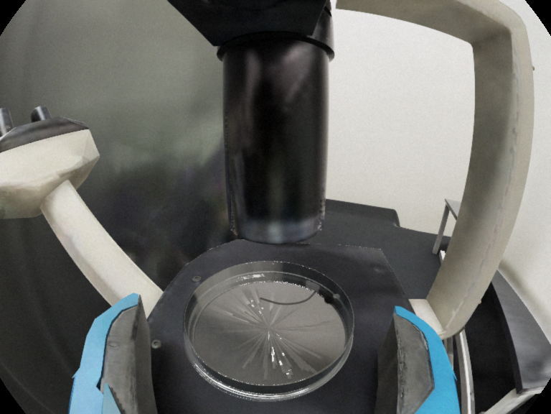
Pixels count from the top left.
From where the picture was taken, the petri dish at x=282, y=344 is about 10.7 cm away.
Relative to the camera, the spot at x=227, y=187 sits at a depth of 9.2 cm.
The distance from the camera to the spot at x=225, y=50 is 7.1 cm.
The estimated distance from the petri dish at x=282, y=344 to the spot at x=227, y=187 is 8.8 cm.
The Euclidean distance from the spot at x=340, y=187 to the spot at x=166, y=355 measures 83.1 cm.
The distance separating the spot at x=257, y=136 and the spot at x=225, y=50 is roughly 3.9 cm.
